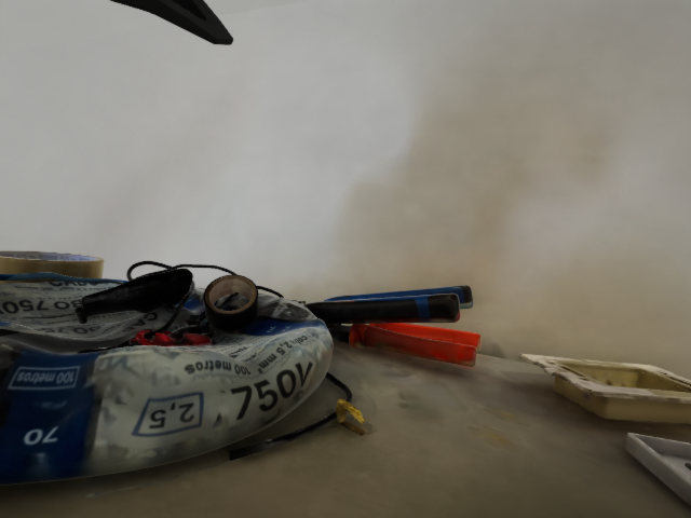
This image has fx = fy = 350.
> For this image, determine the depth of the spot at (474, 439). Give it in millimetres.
175 mm
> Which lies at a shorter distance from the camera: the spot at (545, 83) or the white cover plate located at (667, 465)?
the white cover plate located at (667, 465)
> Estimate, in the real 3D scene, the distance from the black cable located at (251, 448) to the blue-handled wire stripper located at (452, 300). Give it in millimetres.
170 mm
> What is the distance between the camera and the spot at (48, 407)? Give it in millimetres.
116 mm
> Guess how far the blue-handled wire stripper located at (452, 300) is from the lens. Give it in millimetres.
254 mm
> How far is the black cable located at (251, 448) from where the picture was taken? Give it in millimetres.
141 mm
